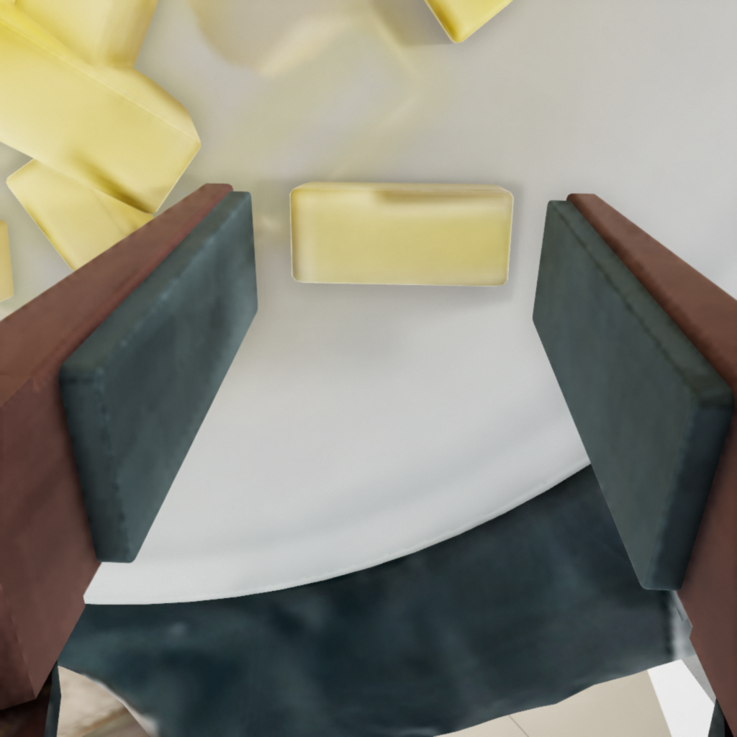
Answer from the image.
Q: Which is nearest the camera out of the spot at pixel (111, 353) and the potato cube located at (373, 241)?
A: the spot at pixel (111, 353)
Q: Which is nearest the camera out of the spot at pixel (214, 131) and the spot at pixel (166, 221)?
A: the spot at pixel (166, 221)
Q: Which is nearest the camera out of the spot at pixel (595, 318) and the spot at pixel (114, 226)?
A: the spot at pixel (595, 318)
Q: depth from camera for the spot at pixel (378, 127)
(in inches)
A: 4.5 inches
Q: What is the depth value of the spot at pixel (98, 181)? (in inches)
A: 4.1 inches
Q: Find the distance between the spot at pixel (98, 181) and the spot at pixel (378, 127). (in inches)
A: 1.7 inches
